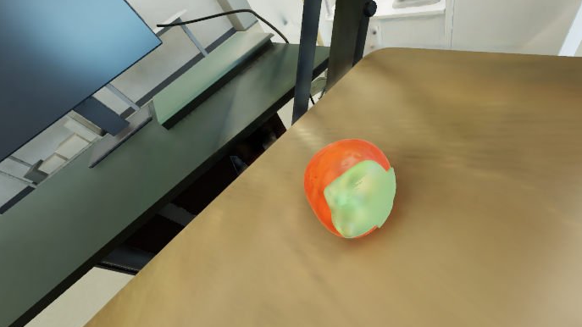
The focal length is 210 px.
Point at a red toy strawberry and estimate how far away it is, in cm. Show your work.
Location: (337, 188)
Edges: (329, 144), (374, 229)
Apparent size = √((374 − 329)² + (229 − 144)²) = 96 px
Physical size ≈ 3.5 cm
Depth = focal length × physical size / apparent size = 210 × 3.5 / 96 = 7.7 cm
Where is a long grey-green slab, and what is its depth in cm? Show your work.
Location: (222, 64)
Edges: (156, 116), (261, 33)
Apparent size = √((261 − 156)² + (116 − 33)²) = 134 px
Physical size ≈ 35.6 cm
Depth = focal length × physical size / apparent size = 210 × 35.6 / 134 = 55.8 cm
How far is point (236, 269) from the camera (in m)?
0.109
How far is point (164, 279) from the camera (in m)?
0.126
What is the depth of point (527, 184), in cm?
7.9
